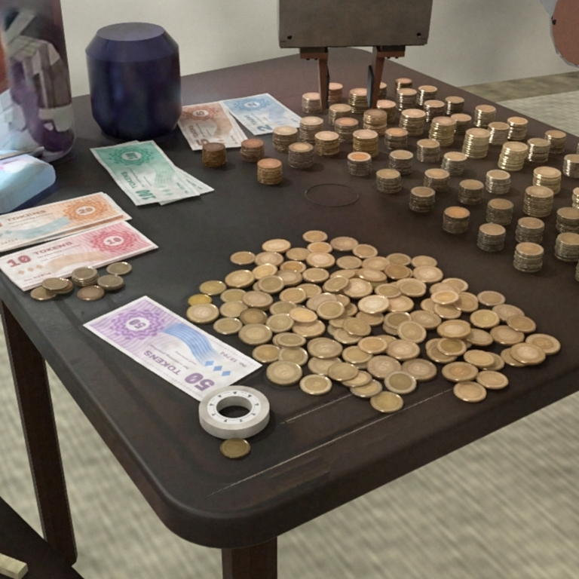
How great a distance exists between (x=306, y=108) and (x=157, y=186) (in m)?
0.288

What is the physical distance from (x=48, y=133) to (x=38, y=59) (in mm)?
84

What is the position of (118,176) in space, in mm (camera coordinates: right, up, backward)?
(-189, 126, -1010)

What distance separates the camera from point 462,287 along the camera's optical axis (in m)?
0.813

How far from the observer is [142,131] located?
1098 millimetres

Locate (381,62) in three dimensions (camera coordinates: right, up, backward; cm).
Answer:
(9.0, 22.3, -90.0)

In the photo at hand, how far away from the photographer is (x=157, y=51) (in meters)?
1.063

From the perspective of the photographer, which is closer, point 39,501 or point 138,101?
point 138,101

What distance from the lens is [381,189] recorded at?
0.985 metres

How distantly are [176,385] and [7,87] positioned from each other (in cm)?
47.0

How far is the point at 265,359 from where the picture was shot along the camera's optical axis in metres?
0.719

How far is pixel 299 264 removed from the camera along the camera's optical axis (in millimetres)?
847

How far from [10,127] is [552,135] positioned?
0.622m

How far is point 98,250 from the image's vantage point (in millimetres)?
864

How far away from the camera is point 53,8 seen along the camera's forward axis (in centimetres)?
98.4

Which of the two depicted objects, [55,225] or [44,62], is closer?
[55,225]

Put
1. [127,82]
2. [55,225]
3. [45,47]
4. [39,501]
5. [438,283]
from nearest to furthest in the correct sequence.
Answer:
[438,283], [55,225], [45,47], [127,82], [39,501]
